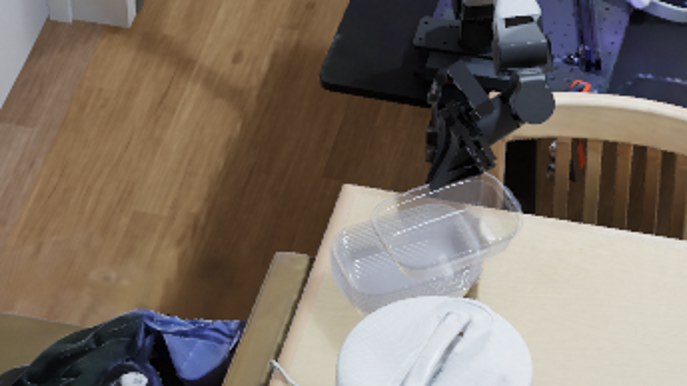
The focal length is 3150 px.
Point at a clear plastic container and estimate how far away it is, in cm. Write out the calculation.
Position in the image: (462, 239)
Edges: (379, 247), (517, 202)
Apparent span = sqrt((517 - 379)**2 + (247 - 202)**2) = 145 px
Real span ~ 21.0 cm
Distance from the camera = focal length * real span / apparent span = 3150 * 21.0 / 145 = 456.2 cm
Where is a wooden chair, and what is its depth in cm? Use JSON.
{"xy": [632, 125], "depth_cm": 471.0}
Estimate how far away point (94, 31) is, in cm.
615.6
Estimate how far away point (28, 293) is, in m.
5.677
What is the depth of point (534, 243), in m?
4.653
